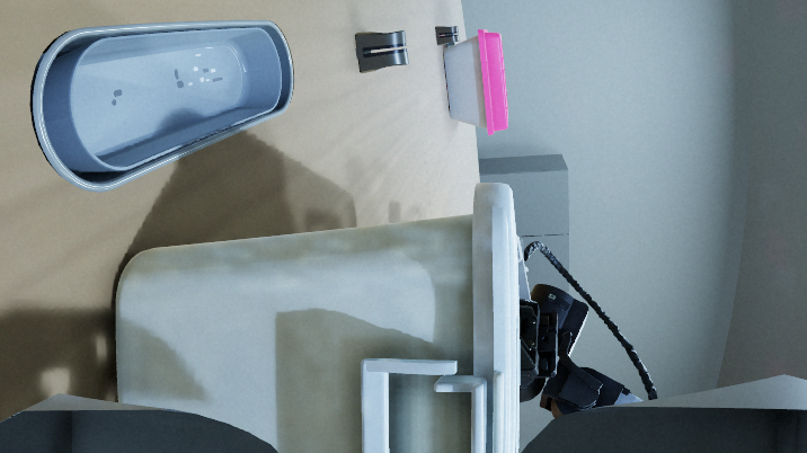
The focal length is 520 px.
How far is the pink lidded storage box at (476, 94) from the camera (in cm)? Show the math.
True span ≈ 20.9 cm
Edge pixels: (471, 37), (480, 127)
Span in pixels = √((480 - 471)² + (127 - 37)²) = 90 px
Distance from the camera = focal length × true span / span in pixels = 520 × 20.9 / 90 = 120.8 cm
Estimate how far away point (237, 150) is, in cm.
28.0
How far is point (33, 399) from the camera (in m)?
0.133
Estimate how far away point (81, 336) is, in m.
0.160
